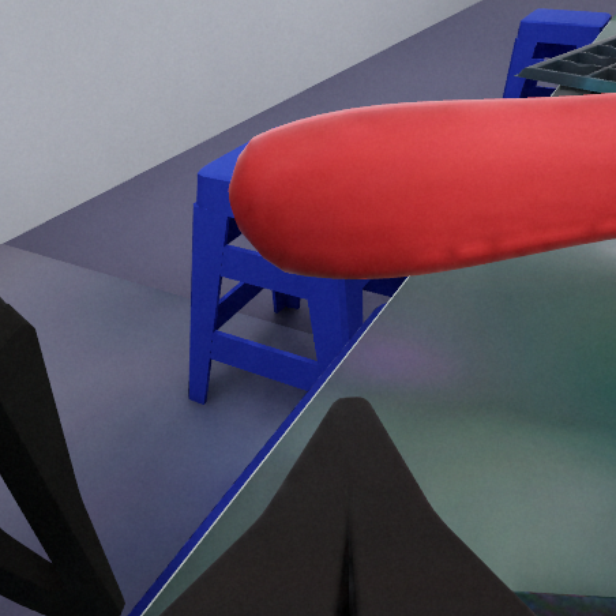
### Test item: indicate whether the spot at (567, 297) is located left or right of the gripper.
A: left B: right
B

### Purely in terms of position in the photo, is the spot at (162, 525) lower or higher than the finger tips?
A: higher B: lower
B

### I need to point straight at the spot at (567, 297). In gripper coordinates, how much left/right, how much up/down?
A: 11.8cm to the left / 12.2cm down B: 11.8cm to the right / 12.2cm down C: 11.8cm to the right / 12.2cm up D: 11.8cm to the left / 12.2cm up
B

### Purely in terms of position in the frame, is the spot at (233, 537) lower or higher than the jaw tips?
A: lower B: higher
A

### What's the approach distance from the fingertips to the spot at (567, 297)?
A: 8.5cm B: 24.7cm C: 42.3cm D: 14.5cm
B

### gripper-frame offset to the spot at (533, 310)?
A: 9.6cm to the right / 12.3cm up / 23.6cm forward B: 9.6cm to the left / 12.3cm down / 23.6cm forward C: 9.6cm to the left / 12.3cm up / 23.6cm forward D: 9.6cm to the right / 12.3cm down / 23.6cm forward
D

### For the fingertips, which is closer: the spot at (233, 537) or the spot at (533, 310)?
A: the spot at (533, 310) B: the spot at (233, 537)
B

